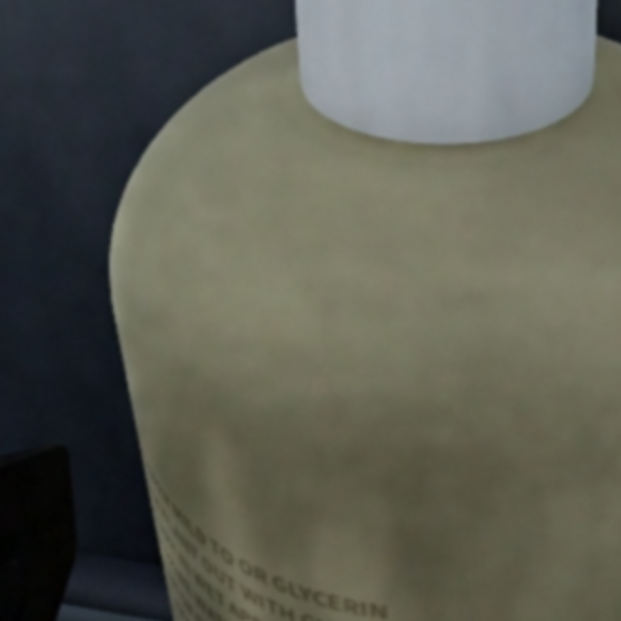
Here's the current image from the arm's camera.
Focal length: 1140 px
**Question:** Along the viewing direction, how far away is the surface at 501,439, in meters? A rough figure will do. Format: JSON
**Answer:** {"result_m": 0.09}

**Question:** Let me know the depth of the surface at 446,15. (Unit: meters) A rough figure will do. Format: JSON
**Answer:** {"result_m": 0.09}

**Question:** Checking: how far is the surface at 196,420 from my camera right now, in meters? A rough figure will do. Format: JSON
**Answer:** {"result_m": 0.11}

